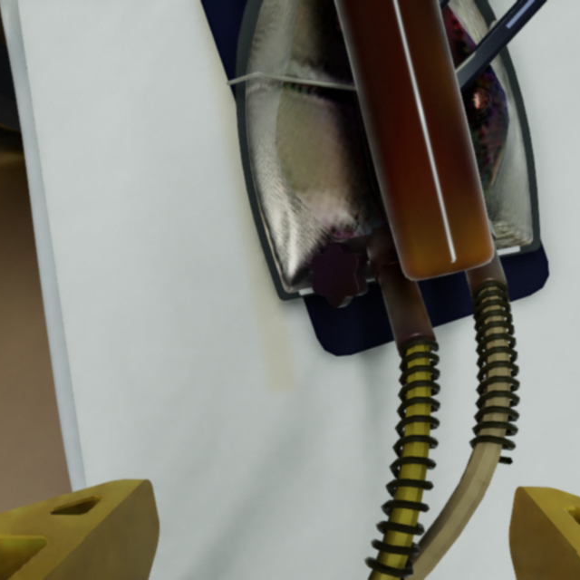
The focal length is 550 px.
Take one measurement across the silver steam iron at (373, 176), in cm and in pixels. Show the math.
Physical size ≈ 13.5 cm
Edge pixels: (244, 176), (536, 176)
Apparent size = 536 - 244 = 292 px
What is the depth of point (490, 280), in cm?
19.6
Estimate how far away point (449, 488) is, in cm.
27.8
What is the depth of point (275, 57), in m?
0.227
